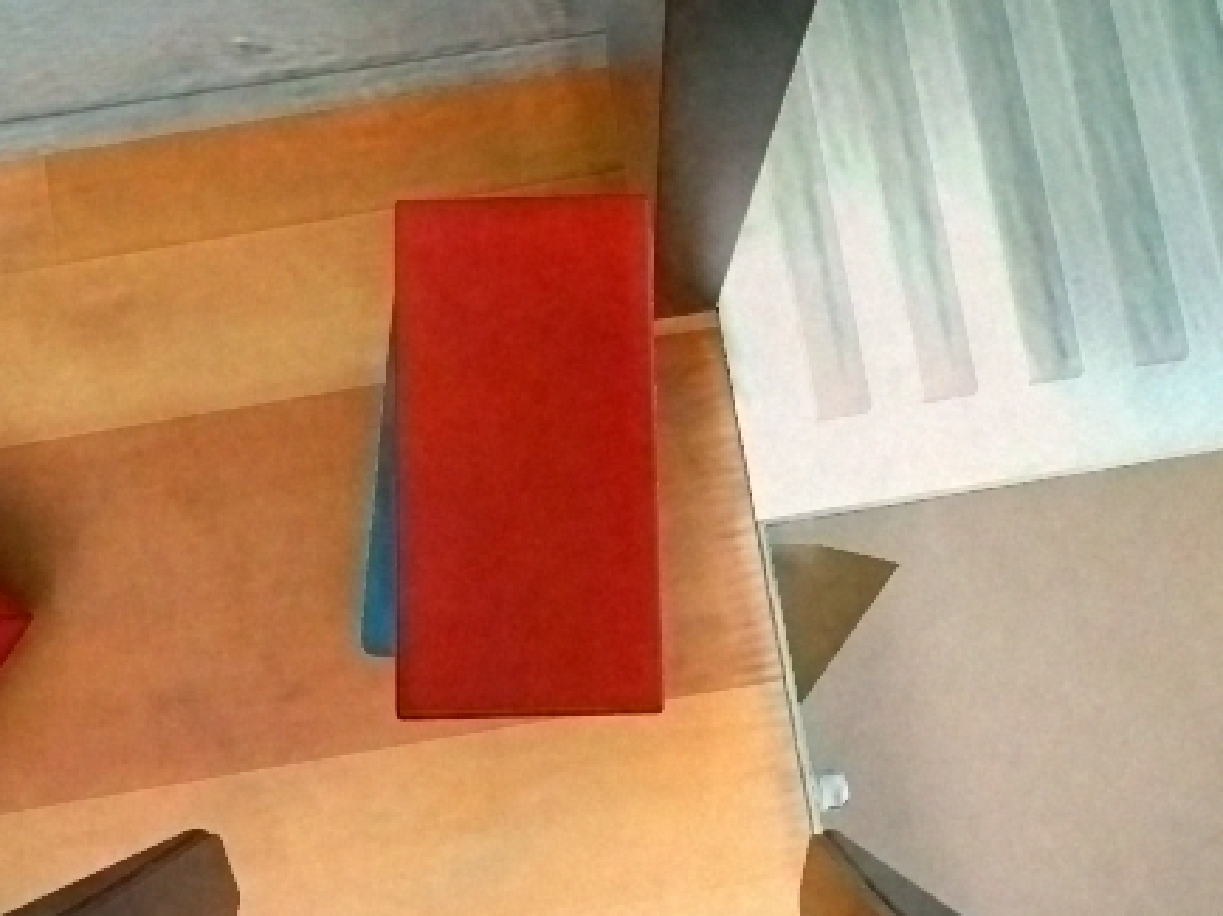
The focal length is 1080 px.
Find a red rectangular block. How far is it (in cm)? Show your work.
Pixel: (519, 480)
Endpoints: (517, 197), (530, 718)
Apparent size = √((530 - 517)² + (718 - 197)²) = 521 px
Physical size ≈ 5.9 cm
Depth = focal length × physical size / apparent size = 1080 × 5.9 / 521 = 12.2 cm
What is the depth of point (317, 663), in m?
0.178
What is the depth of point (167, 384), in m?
0.184
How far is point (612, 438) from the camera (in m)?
0.123
